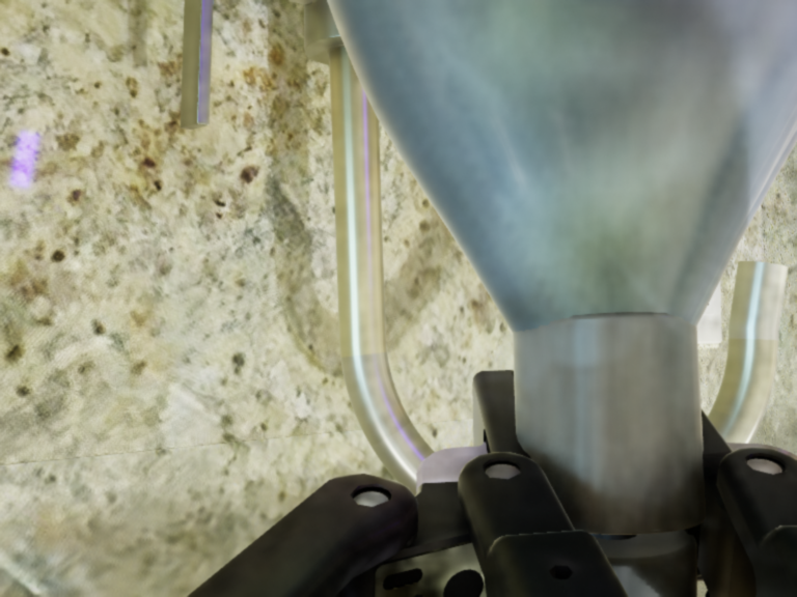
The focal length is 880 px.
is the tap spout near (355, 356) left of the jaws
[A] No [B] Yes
B
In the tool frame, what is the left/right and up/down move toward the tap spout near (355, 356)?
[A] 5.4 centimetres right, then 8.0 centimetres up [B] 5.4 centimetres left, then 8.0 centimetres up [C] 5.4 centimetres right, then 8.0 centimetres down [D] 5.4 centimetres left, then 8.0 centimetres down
D
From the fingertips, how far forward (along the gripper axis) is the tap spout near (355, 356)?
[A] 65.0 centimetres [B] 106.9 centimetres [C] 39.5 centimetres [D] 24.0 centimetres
D
